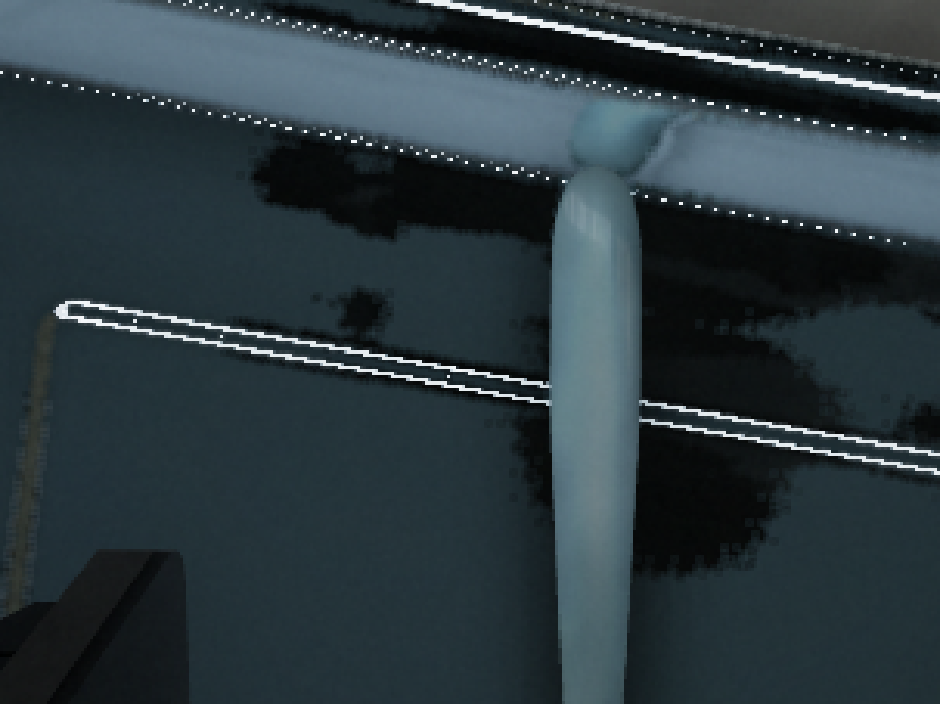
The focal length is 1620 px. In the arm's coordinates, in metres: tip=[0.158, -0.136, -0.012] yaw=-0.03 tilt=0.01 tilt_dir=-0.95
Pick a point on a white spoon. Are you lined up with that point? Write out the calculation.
White spoon: pixel (603, 531)
Where the gripper would land: (582, 429)
Gap right in the picture ≈ 0.003 m
Gap up in the picture ≈ -0.015 m
Picture right, in the arm's axes = (cos(yaw), sin(yaw)) = (cos(-0.03), sin(-0.03)) = (1.000, -0.030)
Picture up, in the arm's axes = (-sin(yaw), cos(yaw)) = (0.030, 1.000)
Move = gap right × picture right + gap up × picture up = 0.003 × (1.000, -0.030) + (-0.015) × (0.030, 1.000) = (0.003, -0.015) m
Target = tip + move = (0.158, -0.136) + (0.003, -0.015) = (0.161, -0.151) m
Length of the move = √(0.003² + (-0.015)²) = 0.015 m
Lined up (within 0.02 m)? 0.015 < 0.02, so yes
